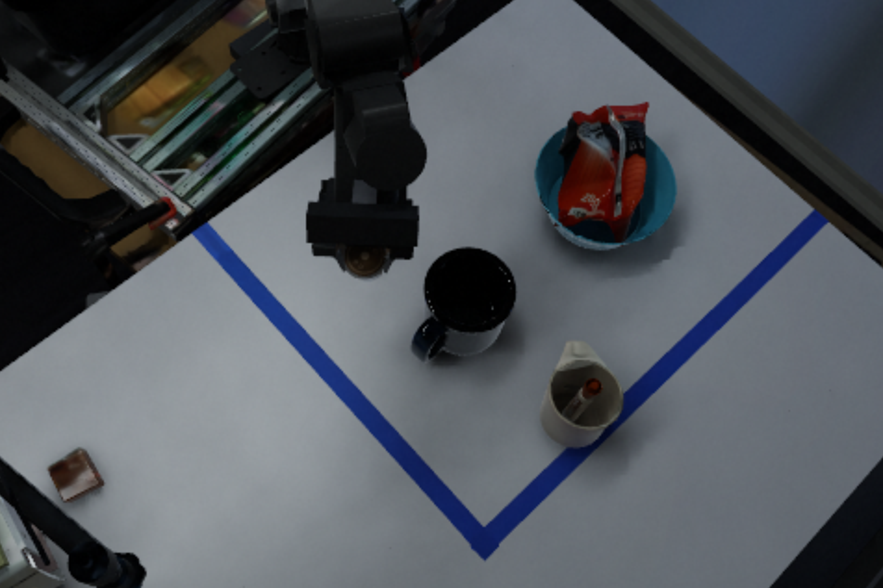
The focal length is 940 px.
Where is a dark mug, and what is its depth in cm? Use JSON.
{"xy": [481, 281], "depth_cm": 111.6}
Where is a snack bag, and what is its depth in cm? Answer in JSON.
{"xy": [587, 180], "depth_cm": 113.2}
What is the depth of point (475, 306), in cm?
112.4
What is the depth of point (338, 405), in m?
1.077
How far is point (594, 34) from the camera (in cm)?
131.8
